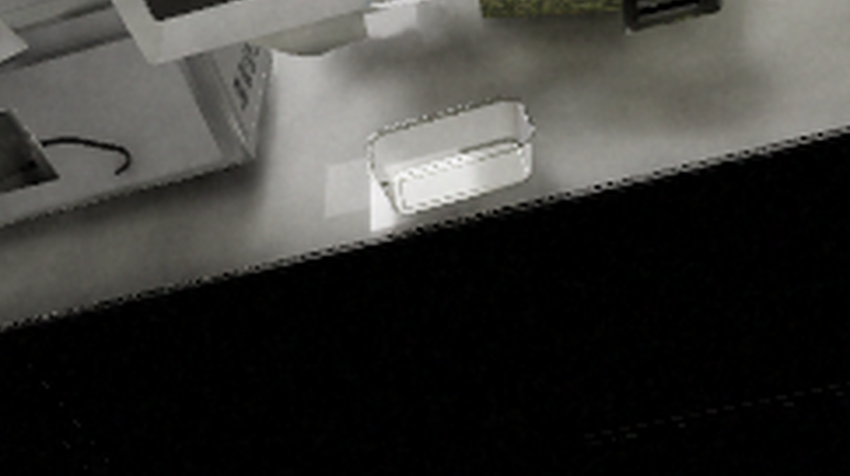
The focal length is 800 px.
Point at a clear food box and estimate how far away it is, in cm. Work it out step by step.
Position in the image: (487, 141)
Endpoints: (371, 179), (534, 132)
Size in the image = sqrt((534 - 371)^2 + (179 - 132)^2) = 170 px
Real size ≈ 18.3 cm
Depth = focal length * real size / size in the image = 800 * 18.3 / 170 = 86.1 cm
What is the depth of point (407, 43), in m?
1.190
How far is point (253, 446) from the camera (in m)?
1.033
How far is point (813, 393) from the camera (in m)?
1.023
